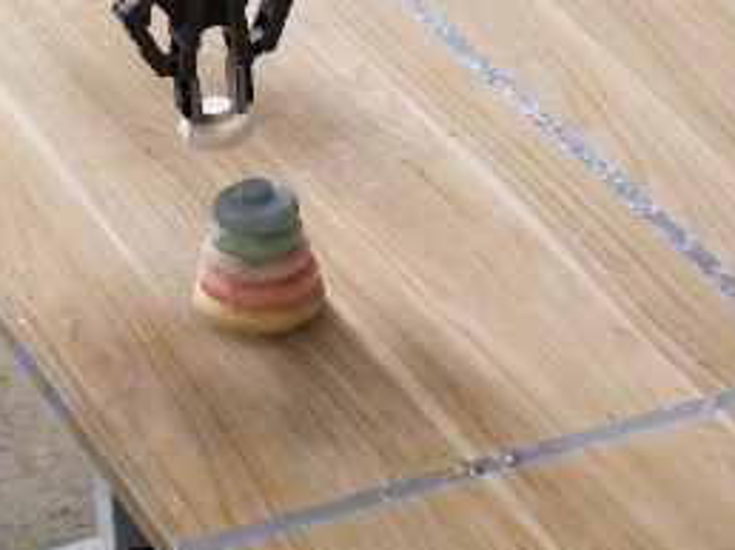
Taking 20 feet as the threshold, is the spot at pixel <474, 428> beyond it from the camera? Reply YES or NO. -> NO
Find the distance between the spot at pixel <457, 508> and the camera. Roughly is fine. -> 9 feet
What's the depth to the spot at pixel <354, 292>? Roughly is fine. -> 10 feet
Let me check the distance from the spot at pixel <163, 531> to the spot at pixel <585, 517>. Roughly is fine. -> 1 foot
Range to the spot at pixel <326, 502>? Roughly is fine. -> 9 feet
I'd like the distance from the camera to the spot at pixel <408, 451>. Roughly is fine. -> 9 feet
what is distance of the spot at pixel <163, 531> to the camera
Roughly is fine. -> 9 feet
